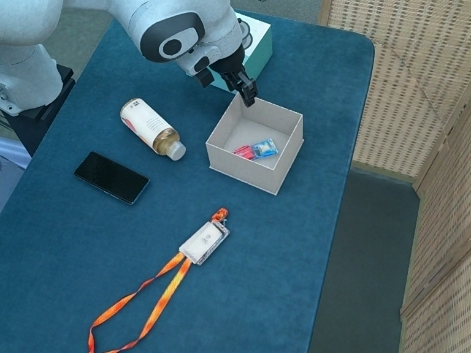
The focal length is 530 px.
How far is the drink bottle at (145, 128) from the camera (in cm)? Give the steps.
Physical span ≈ 6.6 cm
Edges: (139, 136), (158, 115)
Span in pixels = √((158 − 139)² + (136 − 115)²) = 28 px
Depth = focal length × physical span / span in pixels = 530 × 6.6 / 28 = 124.9 cm
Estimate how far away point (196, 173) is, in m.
1.200
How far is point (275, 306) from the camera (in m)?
1.041
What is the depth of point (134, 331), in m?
1.023
